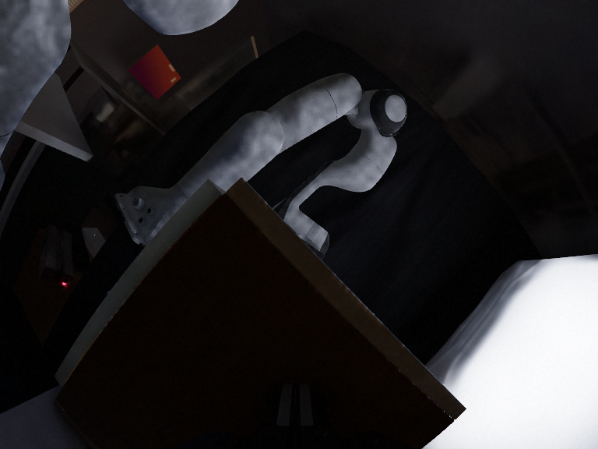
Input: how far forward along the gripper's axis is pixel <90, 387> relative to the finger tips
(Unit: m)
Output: 0.006 m from the fingertips.
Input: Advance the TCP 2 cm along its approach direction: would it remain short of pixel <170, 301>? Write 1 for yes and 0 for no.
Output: 0
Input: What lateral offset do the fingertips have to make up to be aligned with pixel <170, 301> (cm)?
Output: 6.5 cm left, more or less.
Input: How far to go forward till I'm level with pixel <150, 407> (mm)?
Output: 7 mm in the pointing direction.
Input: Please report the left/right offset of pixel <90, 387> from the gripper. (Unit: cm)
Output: 14.5 cm left, more or less.
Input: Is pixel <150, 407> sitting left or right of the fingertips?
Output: Left, no doubt.
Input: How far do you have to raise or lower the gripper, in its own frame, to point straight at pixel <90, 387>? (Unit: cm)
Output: Move the gripper 2.3 cm down.
